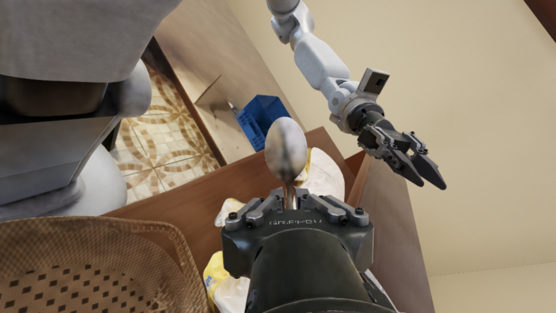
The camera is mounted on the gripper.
- What distance is the silver spoon near x=288, y=139 from the camera at? In cm, please.
- 18 centimetres
- For this image, determine the depth of the point at x=111, y=132. In cm, please.
- 100 centimetres
- What's the range from the camera to the point at x=204, y=277? In cm, please.
- 44 centimetres
- How far apart, point to point, are the point at x=2, y=136 and the silver spoon near x=288, y=139? In cm, please.
- 43 centimetres
- Compare the depth of the point at x=311, y=305 and the point at x=266, y=212. Which is farther?
- the point at x=266, y=212
